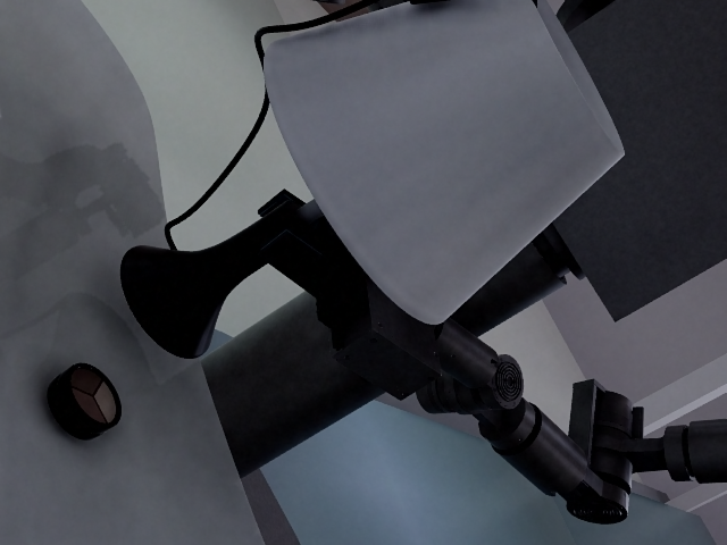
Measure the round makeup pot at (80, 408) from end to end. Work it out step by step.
Physical size ~ 4.8 cm
Opposite edges: (63, 371), (104, 432)
Size in pixels = sqrt((104 - 63)**2 + (432 - 371)**2) = 73 px
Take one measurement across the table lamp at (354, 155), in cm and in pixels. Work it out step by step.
Physical size ~ 19.1 cm
Opposite edges: (316, 28), (399, 306)
Size in pixels = sqrt((399 - 316)**2 + (306 - 28)**2) = 290 px
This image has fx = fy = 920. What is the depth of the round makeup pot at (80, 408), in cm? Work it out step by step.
Distance from the camera = focal length * physical size / size in pixels = 920 * 4.8 / 73 = 60.5 cm
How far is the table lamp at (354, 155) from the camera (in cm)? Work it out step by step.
Distance from the camera = focal length * physical size / size in pixels = 920 * 19.1 / 290 = 60.6 cm
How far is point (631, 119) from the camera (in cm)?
93.5
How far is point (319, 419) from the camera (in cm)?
109.3
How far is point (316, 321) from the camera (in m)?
1.058
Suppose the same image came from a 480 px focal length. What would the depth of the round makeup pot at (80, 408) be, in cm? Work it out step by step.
Distance from the camera = focal length * physical size / size in pixels = 480 * 4.8 / 73 = 31.6 cm
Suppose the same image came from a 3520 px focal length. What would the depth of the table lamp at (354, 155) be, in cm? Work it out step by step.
Distance from the camera = focal length * physical size / size in pixels = 3520 * 19.1 / 290 = 231.8 cm
